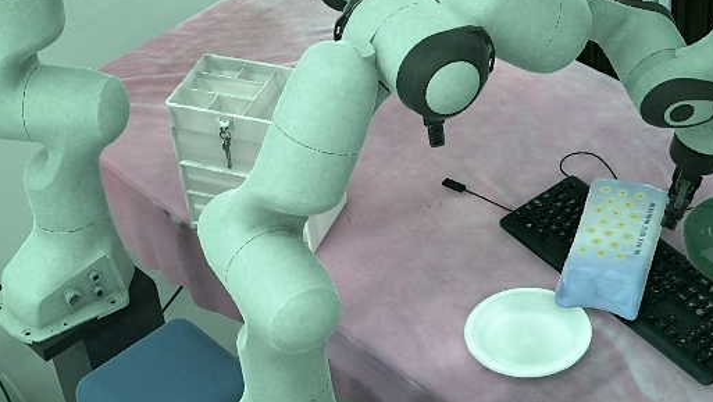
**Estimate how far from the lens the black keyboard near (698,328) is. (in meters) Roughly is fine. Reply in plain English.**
I'd say 2.3 metres.

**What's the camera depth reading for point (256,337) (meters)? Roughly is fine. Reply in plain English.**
Estimated at 1.9 metres.

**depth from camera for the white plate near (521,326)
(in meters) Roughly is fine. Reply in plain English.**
Roughly 2.3 metres from the viewpoint.

